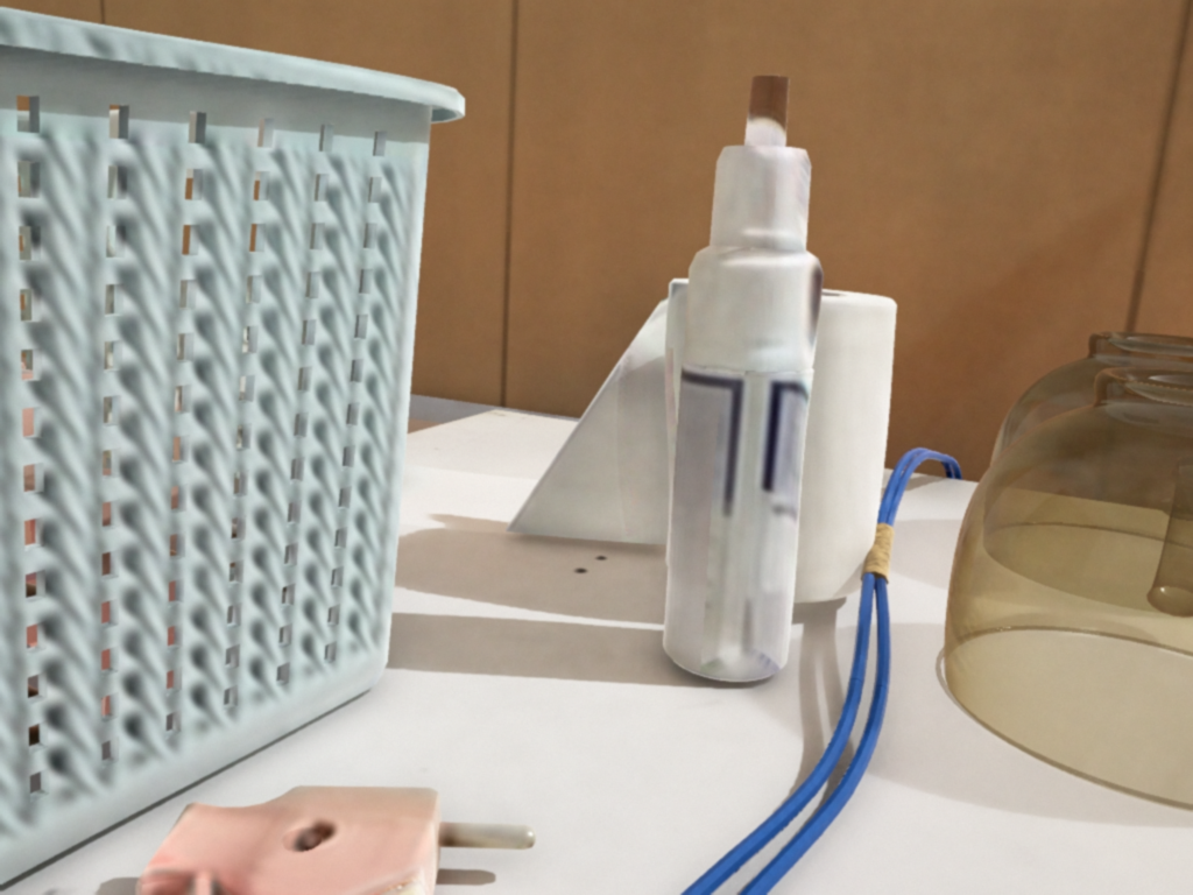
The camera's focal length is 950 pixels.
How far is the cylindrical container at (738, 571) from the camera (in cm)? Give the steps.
Real size ≈ 14.9 cm
Edges: (719, 679), (774, 74)
Size in pixels = sqrt((774 - 719)^2 + (679 - 74)^2) = 607 px
Distance from the camera = focal length * real size / size in pixels = 950 * 14.9 / 607 = 23.3 cm
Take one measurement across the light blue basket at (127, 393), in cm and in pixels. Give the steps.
Real size ≈ 13.6 cm
Edges: (232, 46), (232, 762)
Size in pixels = 762 - 46 = 716 px
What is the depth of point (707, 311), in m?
0.230
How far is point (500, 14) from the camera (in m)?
1.052
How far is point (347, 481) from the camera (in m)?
0.206
